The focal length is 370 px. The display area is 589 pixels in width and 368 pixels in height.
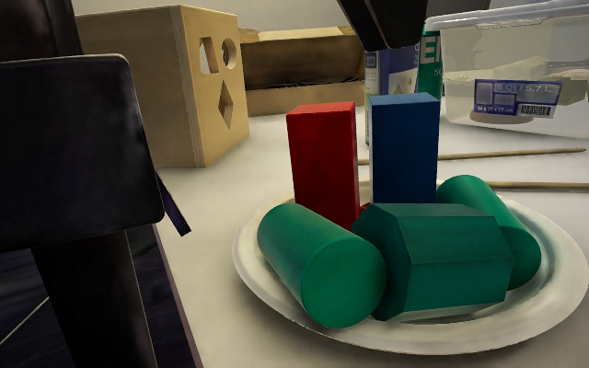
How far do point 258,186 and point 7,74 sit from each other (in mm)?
230

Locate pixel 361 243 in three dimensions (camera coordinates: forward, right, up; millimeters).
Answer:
(114, 21, -18)

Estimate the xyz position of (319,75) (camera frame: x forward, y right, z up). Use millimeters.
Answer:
(723, 50, 212)

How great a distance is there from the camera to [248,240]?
0.174 meters

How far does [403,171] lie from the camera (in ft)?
0.577

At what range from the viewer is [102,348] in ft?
0.323

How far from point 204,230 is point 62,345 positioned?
1298 millimetres

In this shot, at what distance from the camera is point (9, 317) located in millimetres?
1355

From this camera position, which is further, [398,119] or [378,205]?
[398,119]

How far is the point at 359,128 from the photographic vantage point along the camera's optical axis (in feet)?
1.549

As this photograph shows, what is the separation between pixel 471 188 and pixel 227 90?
0.972ft

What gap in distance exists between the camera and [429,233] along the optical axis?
0.115m

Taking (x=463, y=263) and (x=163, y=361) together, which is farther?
(x=163, y=361)

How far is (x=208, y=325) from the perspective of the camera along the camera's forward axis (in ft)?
0.485

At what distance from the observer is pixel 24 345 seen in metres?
1.214

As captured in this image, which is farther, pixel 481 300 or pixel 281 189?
pixel 281 189

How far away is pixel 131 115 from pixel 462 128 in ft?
1.397
